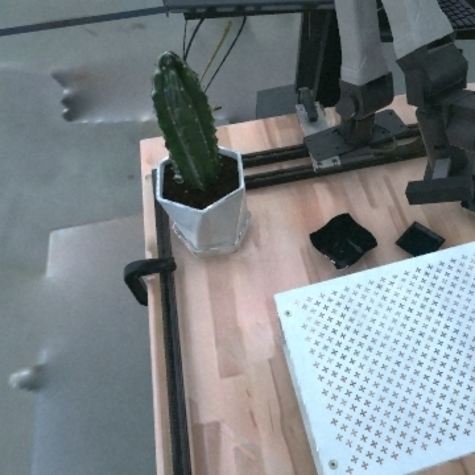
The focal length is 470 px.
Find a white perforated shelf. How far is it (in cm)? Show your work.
Pixel: (308, 383)
Edges: (416, 256), (471, 453)
Apparent size = √((471 - 416)² + (453 - 256)²) = 205 px
Physical size ≈ 23.2 cm
Distance from the camera = focal length × physical size / apparent size = 470 × 23.2 / 205 = 53.2 cm
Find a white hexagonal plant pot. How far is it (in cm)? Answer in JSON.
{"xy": [190, 188], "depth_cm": 69.9}
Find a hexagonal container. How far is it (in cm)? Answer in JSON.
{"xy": [230, 250], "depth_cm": 78.0}
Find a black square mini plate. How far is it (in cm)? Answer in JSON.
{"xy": [425, 244], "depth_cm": 79.3}
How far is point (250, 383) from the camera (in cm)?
67.1
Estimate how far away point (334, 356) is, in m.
0.531
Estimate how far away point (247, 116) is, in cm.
221.7
